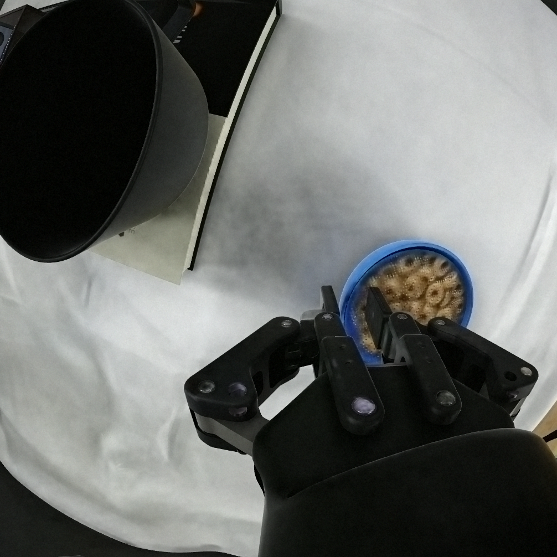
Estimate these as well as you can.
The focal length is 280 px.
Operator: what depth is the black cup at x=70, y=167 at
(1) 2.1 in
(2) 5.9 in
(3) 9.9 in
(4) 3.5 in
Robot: 2
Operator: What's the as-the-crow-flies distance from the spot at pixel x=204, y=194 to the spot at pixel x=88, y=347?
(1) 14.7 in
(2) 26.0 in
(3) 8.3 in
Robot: 3
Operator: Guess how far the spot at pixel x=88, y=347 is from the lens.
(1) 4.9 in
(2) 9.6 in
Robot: 2
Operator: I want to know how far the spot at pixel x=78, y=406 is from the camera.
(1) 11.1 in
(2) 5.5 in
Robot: 1
